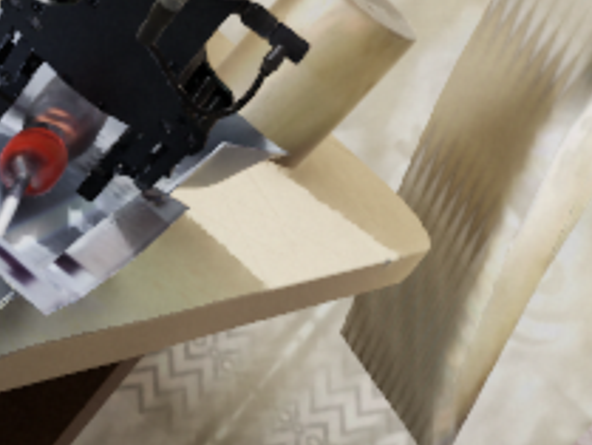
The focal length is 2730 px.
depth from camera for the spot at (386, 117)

5.1 ft

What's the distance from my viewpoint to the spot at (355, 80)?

4.3 ft

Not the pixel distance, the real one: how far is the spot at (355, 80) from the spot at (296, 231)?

0.3 ft

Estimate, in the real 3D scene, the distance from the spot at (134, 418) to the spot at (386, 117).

0.8 ft

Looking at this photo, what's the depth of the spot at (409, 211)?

4.7 ft

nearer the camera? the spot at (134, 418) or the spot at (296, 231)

the spot at (296, 231)

